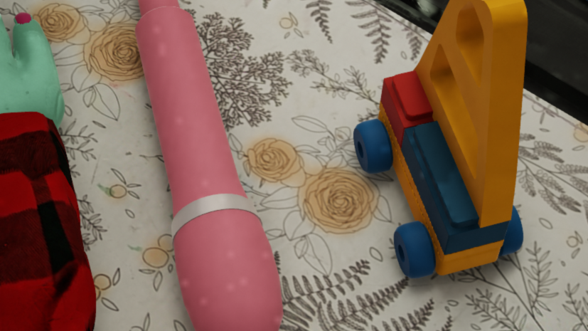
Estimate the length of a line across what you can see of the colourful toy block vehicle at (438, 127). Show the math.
True span ~ 13.1 cm
Endpoints: (436, 272), (441, 15)
Apparent span = sqrt((441 - 436)**2 + (272 - 15)**2) = 257 px
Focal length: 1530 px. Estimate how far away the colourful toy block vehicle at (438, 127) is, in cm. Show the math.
Depth = focal length * true span / apparent span = 1530 * 13.1 / 257 = 78.0 cm
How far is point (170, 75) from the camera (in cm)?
78.7
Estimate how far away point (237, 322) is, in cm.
70.4
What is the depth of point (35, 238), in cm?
70.4
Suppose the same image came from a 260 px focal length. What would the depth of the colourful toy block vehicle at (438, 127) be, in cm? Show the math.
Depth = focal length * true span / apparent span = 260 * 13.1 / 257 = 13.3 cm
